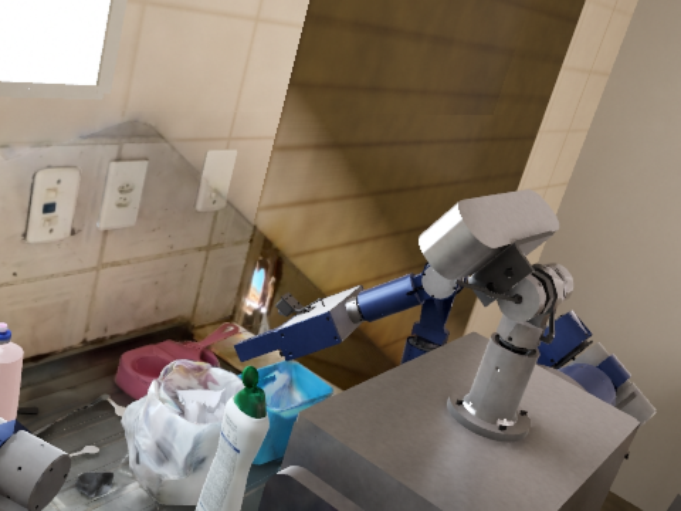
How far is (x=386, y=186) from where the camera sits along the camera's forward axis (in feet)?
6.727

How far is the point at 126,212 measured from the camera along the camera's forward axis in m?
1.381

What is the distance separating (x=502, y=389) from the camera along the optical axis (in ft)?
2.043

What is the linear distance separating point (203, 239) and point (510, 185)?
4.640 feet

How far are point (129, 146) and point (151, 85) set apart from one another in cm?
10.4

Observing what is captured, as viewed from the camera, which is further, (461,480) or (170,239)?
(170,239)

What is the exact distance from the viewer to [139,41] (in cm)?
125.9

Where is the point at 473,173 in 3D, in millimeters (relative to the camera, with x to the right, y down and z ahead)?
(397, -244, 2433)

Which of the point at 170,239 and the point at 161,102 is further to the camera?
the point at 170,239

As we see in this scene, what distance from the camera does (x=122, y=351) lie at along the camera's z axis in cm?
149.4

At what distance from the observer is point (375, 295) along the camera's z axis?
42.70 inches

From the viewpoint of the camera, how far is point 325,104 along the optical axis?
170.1 cm

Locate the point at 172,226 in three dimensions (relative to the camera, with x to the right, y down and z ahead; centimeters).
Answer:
(-30.3, -5.2, 149.2)

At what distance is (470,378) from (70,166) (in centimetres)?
79.2

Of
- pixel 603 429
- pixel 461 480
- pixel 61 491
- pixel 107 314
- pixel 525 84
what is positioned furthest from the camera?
pixel 525 84

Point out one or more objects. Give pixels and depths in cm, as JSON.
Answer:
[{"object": "white cleaner bottle", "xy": [236, 466], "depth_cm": 105.9}]

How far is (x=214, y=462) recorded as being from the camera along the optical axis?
1092mm

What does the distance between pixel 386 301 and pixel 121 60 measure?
553 mm
